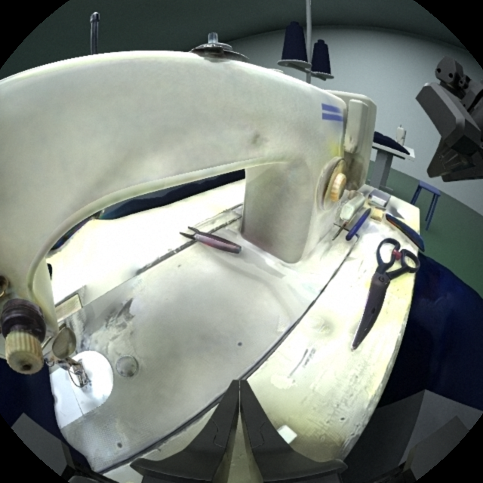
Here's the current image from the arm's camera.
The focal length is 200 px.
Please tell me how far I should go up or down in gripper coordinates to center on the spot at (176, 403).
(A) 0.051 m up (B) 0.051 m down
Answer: B
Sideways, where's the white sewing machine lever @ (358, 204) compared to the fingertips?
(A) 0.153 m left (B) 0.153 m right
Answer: B
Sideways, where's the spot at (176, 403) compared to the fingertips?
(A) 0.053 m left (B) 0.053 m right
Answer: A
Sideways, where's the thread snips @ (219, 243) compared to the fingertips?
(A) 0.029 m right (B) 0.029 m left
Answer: B
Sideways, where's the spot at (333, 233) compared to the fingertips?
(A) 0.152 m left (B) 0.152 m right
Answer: B
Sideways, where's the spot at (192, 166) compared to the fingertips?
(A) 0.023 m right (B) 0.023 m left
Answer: B
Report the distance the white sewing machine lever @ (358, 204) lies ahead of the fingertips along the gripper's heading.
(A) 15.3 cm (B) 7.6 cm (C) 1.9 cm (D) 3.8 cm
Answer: A
